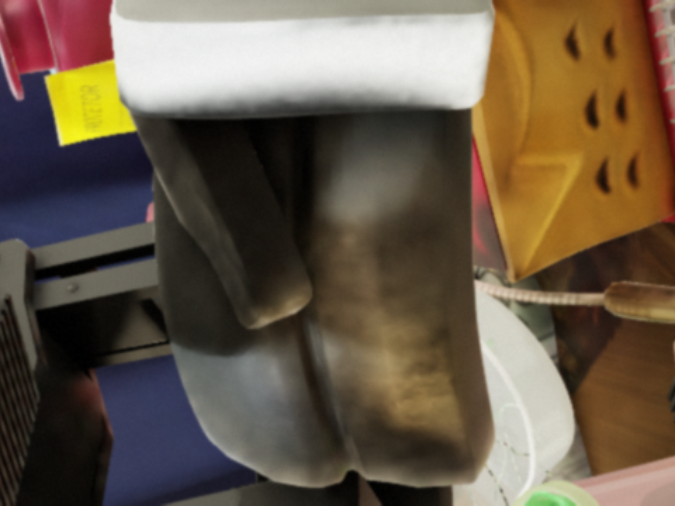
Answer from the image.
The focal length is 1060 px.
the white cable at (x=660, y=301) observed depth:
34.3 centimeters
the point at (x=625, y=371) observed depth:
41.2 centimeters
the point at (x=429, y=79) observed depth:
6.9 centimeters
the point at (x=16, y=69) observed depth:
45.6 centimeters
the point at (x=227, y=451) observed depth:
11.8 centimeters
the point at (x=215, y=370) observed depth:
10.3 centimeters
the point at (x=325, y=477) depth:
11.6 centimeters
